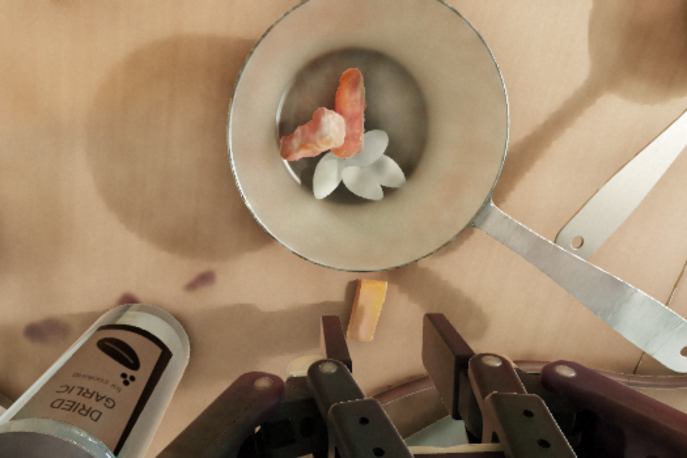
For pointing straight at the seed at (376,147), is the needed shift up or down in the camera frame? Up.
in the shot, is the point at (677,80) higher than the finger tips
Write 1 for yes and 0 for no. 1.
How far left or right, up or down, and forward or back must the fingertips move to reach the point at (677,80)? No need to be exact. Right by 12cm, up by 10cm and forward by 2cm.
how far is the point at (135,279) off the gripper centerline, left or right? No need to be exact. Left by 10cm.
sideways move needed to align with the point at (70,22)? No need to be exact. Left by 11cm.
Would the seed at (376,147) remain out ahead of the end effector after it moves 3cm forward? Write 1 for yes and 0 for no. 0
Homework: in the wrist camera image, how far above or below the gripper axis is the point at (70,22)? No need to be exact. Up by 11cm.
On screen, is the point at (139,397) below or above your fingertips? Below.
